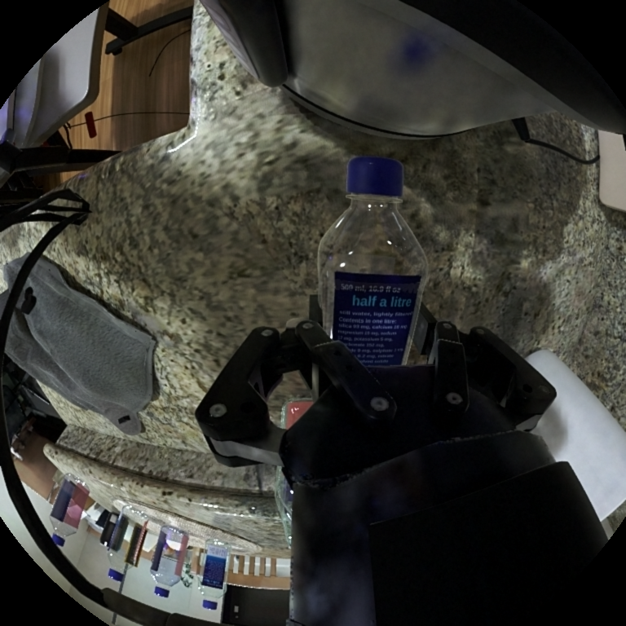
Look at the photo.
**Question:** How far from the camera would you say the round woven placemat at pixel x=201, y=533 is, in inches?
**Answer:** Estimated at 15 in.

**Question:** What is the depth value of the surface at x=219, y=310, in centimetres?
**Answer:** Maybe 26 cm.

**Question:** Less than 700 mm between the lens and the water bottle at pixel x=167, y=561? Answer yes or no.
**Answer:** yes

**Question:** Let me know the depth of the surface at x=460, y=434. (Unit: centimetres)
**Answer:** I'd say 6 cm.

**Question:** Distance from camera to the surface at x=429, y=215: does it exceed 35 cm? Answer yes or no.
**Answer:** no

